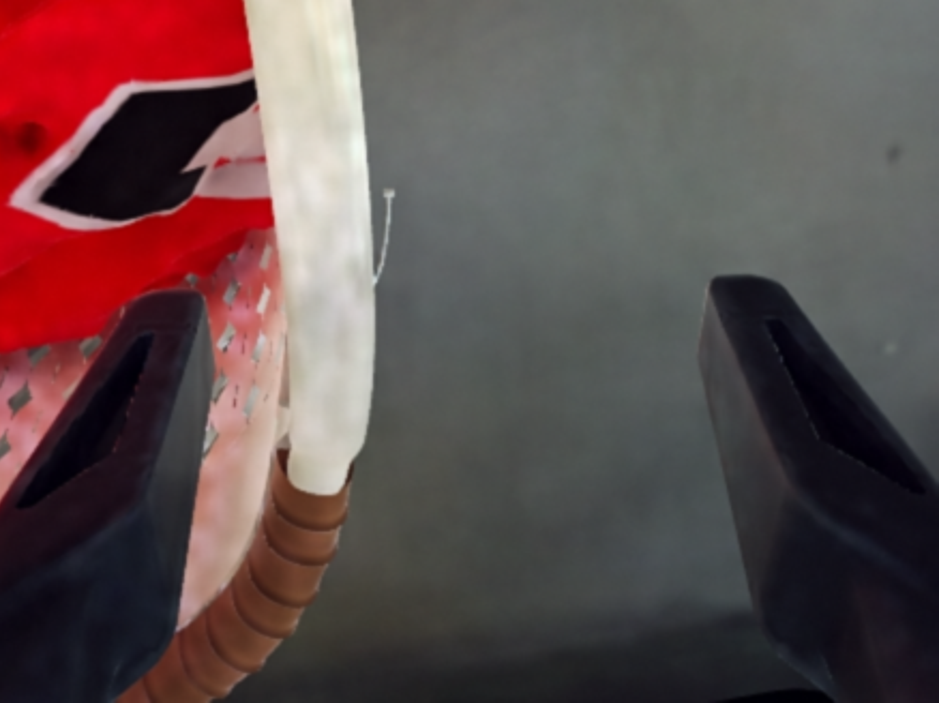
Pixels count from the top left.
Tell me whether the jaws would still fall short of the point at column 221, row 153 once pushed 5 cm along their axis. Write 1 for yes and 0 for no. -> 1
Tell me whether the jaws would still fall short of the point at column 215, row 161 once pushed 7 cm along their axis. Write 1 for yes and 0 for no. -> 1
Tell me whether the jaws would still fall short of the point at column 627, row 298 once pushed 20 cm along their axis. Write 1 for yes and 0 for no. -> 0
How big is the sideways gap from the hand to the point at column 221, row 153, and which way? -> It comes to 4 cm left.
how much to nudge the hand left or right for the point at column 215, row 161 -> 4 cm left or so.
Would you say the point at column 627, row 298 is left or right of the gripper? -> Going by the photo, right.
